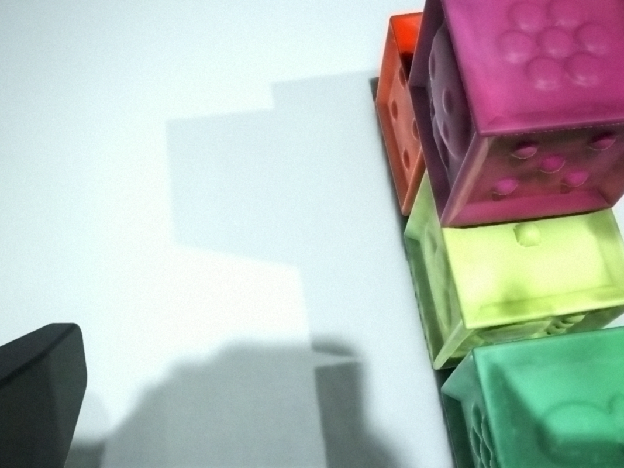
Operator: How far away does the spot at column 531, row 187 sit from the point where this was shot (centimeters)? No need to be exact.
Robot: 21
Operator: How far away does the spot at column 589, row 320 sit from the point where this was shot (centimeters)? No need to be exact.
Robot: 24
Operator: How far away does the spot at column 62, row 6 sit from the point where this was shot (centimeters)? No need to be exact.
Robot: 32
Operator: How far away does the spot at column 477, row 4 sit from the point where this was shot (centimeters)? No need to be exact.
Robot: 19
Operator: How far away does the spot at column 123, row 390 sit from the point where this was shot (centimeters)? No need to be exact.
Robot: 26
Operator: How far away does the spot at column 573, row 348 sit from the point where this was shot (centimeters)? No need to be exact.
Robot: 21
